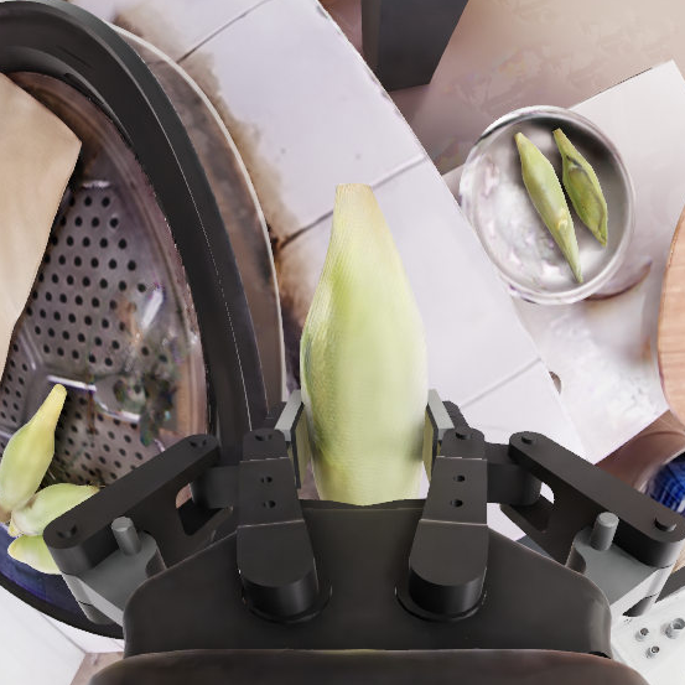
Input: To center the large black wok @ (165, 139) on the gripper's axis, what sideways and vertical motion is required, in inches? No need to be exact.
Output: Left by 4 inches and up by 5 inches
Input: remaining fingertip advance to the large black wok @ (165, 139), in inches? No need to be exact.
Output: 2 inches
